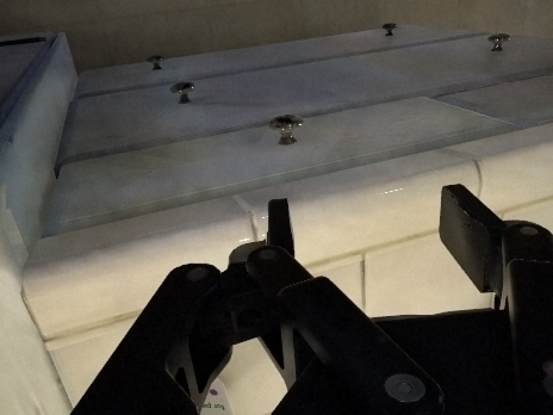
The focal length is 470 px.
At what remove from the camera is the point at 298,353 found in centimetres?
10.3

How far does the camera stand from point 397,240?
0.305m

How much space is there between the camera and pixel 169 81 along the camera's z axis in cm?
73.3

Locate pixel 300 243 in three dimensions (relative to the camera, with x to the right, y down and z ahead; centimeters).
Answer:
(1.5, 2.2, 27.9)

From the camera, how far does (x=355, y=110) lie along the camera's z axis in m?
0.474

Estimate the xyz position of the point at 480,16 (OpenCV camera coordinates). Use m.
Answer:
(0.569, -0.532, 1.302)

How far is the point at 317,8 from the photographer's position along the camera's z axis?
1148 millimetres

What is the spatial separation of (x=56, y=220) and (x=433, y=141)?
11.03 inches

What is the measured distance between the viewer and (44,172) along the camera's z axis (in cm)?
38.6

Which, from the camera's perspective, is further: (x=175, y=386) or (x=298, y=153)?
(x=298, y=153)

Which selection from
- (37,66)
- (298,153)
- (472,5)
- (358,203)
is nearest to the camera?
(358,203)

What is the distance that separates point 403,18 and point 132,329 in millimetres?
1297

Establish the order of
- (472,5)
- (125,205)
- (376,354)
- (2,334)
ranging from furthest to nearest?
(472,5)
(125,205)
(2,334)
(376,354)

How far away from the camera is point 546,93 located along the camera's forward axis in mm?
472

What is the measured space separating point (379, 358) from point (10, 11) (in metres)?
1.111

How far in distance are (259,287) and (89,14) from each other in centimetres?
105.2

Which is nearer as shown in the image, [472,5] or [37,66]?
[37,66]

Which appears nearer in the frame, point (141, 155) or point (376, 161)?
point (376, 161)

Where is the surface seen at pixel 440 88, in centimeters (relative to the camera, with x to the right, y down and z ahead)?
(18.5, -13.3, 52.6)

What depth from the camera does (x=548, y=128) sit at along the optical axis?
360mm

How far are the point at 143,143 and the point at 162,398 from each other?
390mm

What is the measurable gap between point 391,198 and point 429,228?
42 mm

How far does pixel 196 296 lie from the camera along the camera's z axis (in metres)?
0.109
